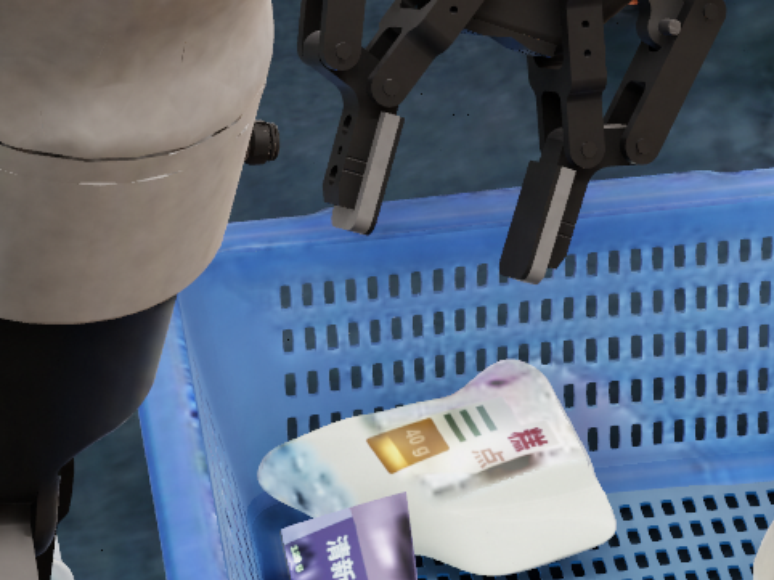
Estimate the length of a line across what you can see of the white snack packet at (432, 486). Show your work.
True size ≈ 5.8 cm
Edges: (402, 406), (463, 570)
Size in pixels = √((463 - 402)² + (570 - 406)²) = 175 px
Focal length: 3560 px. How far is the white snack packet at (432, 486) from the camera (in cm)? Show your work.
Distance from the camera = focal length × true size / size in pixels = 3560 × 5.8 / 175 = 118.0 cm
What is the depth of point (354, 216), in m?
1.083
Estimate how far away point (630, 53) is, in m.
1.432
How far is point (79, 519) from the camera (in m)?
1.207
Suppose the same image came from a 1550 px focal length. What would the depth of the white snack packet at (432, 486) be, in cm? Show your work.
Distance from the camera = focal length × true size / size in pixels = 1550 × 5.8 / 175 = 51.4 cm
